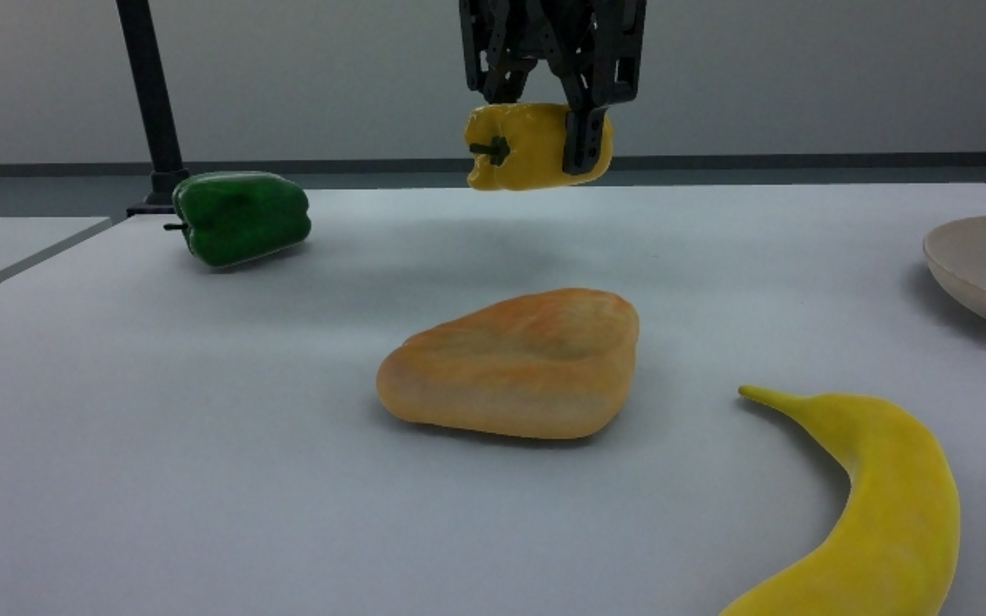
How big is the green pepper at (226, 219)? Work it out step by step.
True size ≈ 9.0 cm
Endpoints: (181, 221), (307, 216)
Size in the image = sqrt((307 - 181)^2 + (221 - 216)^2) = 126 px
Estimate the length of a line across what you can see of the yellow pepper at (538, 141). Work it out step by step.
True size ≈ 5.1 cm
Endpoints: (538, 103), (538, 189)
Size in the image = 189 - 103 = 86 px
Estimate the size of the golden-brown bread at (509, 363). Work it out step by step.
True size ≈ 11.3 cm
Endpoints: (380, 363), (634, 363)
Size in the image = 634 - 380 = 254 px
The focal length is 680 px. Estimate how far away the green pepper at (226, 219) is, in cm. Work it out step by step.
Distance = focal length * true size / size in the image = 680 * 9.0 / 126 = 48.6 cm
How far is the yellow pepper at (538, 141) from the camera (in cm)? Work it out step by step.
Distance = focal length * true size / size in the image = 680 * 5.1 / 86 = 40.3 cm
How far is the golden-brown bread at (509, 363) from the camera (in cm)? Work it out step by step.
Distance = focal length * true size / size in the image = 680 * 11.3 / 254 = 30.3 cm
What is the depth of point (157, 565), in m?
0.230
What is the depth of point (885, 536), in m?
0.191
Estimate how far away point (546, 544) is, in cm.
23.5
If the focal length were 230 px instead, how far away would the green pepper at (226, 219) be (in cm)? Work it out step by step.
Distance = focal length * true size / size in the image = 230 * 9.0 / 126 = 16.4 cm
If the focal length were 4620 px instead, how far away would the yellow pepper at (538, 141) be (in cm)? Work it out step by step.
Distance = focal length * true size / size in the image = 4620 * 5.1 / 86 = 274.0 cm
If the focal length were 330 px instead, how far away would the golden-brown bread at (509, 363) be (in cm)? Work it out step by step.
Distance = focal length * true size / size in the image = 330 * 11.3 / 254 = 14.7 cm
